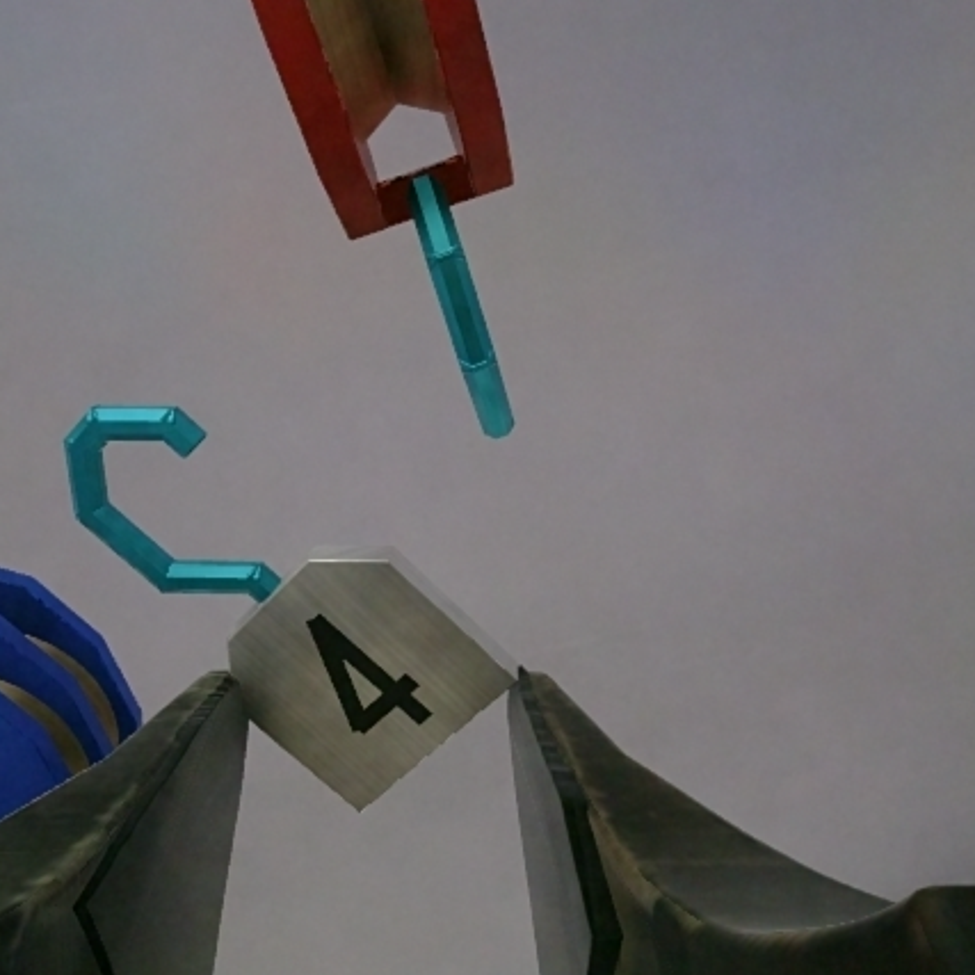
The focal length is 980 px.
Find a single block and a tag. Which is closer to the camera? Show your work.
Single block: at (398, 58), depth: about 10.5 cm
Tag: at (359, 713), depth: about 14.4 cm
Comparison: 10.5 < 14.4
Answer: single block
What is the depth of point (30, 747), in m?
0.131
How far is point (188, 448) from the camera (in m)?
0.132
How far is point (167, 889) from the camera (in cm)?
10.6
